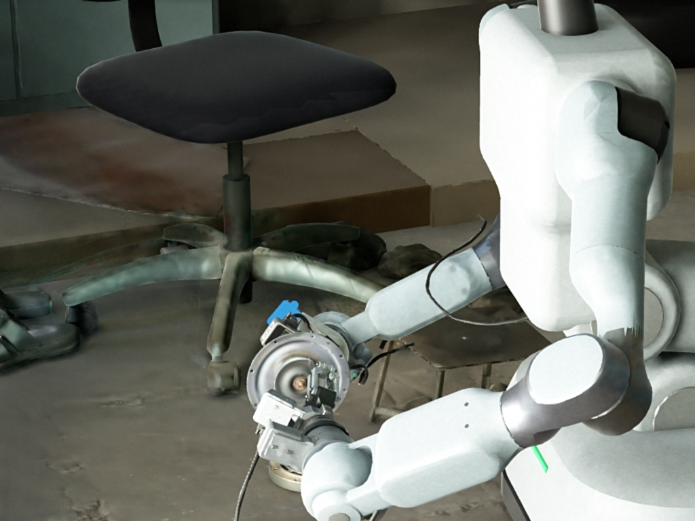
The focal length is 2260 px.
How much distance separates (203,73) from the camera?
12.788 ft

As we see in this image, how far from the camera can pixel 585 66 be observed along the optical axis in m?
2.781

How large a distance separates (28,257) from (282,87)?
2.399 ft

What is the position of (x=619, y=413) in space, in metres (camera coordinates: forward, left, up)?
(2.529, -0.304, -0.171)

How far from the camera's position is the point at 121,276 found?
4.042 metres

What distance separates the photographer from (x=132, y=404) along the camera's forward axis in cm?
380.0

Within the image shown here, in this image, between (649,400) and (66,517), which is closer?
(649,400)

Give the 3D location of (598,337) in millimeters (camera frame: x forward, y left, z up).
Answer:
(2524, -280, -86)

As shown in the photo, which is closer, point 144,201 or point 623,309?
point 623,309

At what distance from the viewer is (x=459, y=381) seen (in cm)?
386.2

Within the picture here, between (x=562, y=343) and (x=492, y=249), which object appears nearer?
(x=562, y=343)

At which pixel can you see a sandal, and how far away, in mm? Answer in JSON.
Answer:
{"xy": [17, 333], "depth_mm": 3950}

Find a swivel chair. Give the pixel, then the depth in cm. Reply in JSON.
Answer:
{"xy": [220, 76], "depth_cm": 387.7}

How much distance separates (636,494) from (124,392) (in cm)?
121.0

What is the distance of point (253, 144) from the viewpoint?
4.813 m

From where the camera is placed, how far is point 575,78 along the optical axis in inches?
109.17

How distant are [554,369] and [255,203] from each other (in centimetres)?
199.6

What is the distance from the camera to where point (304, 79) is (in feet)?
12.697

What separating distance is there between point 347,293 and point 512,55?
1.211 metres
